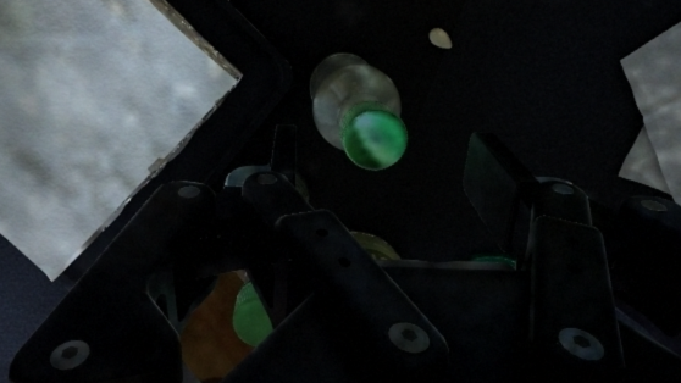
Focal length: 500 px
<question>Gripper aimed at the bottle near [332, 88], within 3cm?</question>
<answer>Yes</answer>
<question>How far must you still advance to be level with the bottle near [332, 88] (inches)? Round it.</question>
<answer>Estimated 3in.</answer>
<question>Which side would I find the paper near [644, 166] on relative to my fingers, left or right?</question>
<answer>Right, judging by the image.</answer>
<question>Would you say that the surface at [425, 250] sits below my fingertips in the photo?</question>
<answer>Yes.</answer>
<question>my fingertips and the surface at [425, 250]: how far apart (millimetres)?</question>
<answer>approx 247mm</answer>
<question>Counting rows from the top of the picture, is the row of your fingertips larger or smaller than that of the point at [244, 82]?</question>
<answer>The row number is larger for the fingertips.</answer>
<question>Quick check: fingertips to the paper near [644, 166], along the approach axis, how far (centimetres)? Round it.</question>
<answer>Estimated 17cm.</answer>
